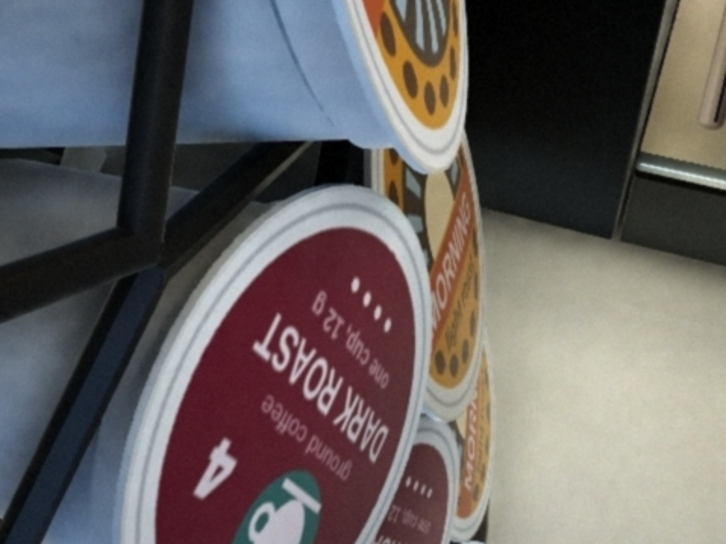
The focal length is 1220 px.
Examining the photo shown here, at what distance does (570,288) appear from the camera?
1.050 ft

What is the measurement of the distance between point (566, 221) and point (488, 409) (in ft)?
0.326

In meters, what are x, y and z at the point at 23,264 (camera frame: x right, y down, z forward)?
(-0.024, -0.001, 0.087)

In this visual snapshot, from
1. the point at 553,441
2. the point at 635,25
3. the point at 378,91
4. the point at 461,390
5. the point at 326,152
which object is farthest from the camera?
the point at 553,441

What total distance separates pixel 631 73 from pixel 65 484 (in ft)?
0.610

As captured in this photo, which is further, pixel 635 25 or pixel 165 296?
pixel 635 25

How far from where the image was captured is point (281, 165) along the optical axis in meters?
0.121

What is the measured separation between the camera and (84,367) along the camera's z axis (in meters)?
0.100

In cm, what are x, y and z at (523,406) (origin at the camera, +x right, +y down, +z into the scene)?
(4.0, 3.4, 30.6)

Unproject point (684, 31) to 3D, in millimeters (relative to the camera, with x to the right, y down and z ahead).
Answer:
(81, -60, 305)

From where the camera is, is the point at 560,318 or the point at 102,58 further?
the point at 560,318

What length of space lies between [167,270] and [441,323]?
0.223 feet

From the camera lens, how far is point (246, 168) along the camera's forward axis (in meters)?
0.115

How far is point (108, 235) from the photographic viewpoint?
9.3 cm

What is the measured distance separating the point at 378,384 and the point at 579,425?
0.182 metres

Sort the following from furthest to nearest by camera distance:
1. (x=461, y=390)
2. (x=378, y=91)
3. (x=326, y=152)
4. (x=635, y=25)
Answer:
(x=635, y=25), (x=461, y=390), (x=326, y=152), (x=378, y=91)

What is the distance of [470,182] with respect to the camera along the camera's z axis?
18.5 centimetres

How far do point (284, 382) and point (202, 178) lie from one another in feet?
0.177

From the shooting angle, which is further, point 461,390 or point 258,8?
point 461,390

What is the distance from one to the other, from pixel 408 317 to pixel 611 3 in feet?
0.431

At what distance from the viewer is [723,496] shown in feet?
0.959

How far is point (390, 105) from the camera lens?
0.099m

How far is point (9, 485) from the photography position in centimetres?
11.5
